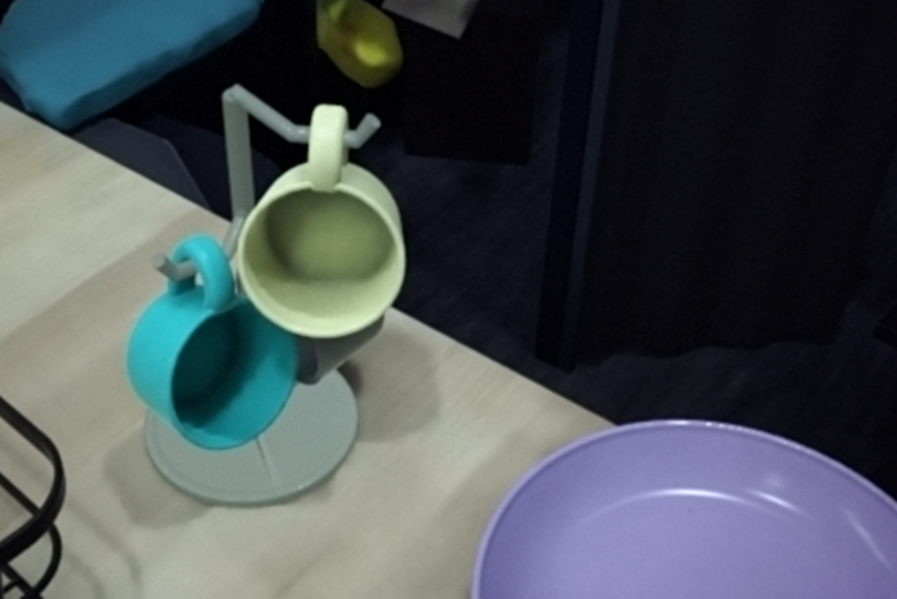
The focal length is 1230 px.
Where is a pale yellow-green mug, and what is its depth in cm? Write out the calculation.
Position in the image: (316, 219)
Edges: (279, 326), (372, 175)
Apparent span = √((372 − 279)² + (326 − 175)²) = 177 px
True span ≈ 6.7 cm
Distance = focal length × true span / apparent span = 1230 × 6.7 / 177 = 46.6 cm
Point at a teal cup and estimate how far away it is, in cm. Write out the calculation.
Position in the image: (216, 348)
Edges: (156, 298), (276, 418)
Apparent span = √((276 − 156)² + (418 − 298)²) = 170 px
True span ≈ 7.0 cm
Distance = focal length × true span / apparent span = 1230 × 7.0 / 170 = 50.6 cm
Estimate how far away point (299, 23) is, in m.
1.61
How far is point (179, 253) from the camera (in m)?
0.48
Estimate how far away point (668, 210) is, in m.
1.63
